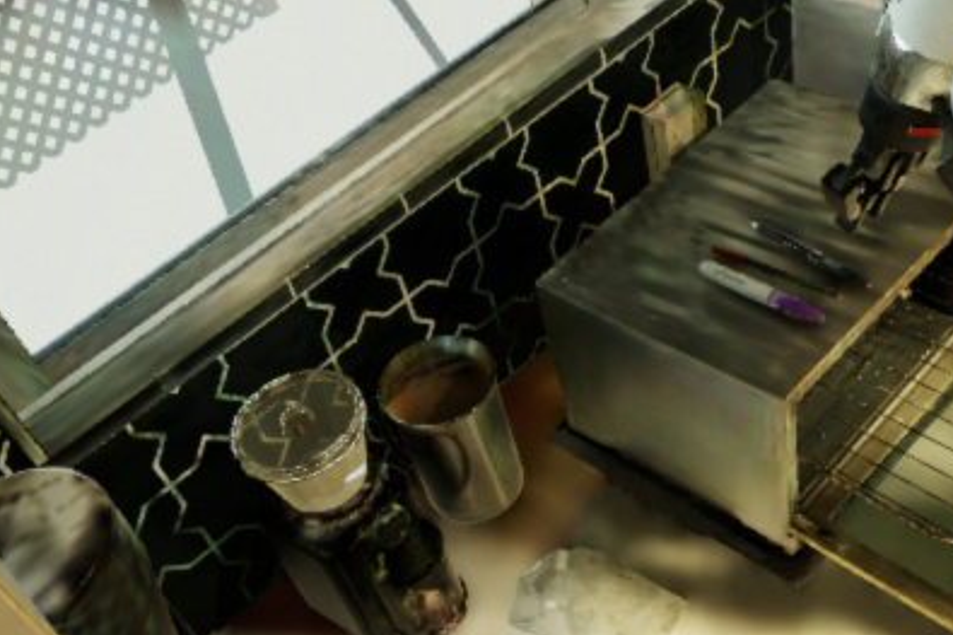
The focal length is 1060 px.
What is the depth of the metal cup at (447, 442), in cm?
120.7
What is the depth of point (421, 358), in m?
1.173
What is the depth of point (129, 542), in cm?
78.7
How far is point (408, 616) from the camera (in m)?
1.089
